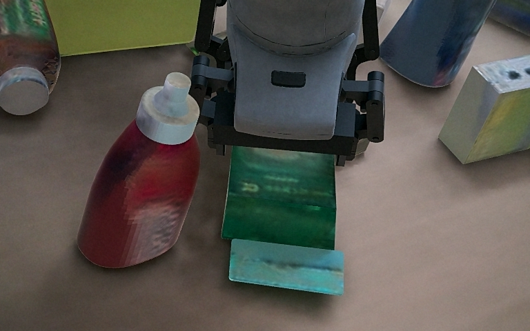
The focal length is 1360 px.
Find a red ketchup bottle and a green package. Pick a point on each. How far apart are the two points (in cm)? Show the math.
Red ketchup bottle: pixel (135, 214), depth ≈ 94.0 cm
Green package: pixel (272, 217), depth ≈ 101.7 cm
Gap in the image plane ≈ 9.5 cm
Depth gap = 101.7 - 94.0 = 7.7 cm
Distance = sqrt(gap in the image plane^2 + depth gap^2) = sqrt(9.5^2 + 7.7^2) = 12.2 cm
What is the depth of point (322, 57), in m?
0.85
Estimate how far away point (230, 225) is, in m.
1.02
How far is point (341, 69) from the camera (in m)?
0.85
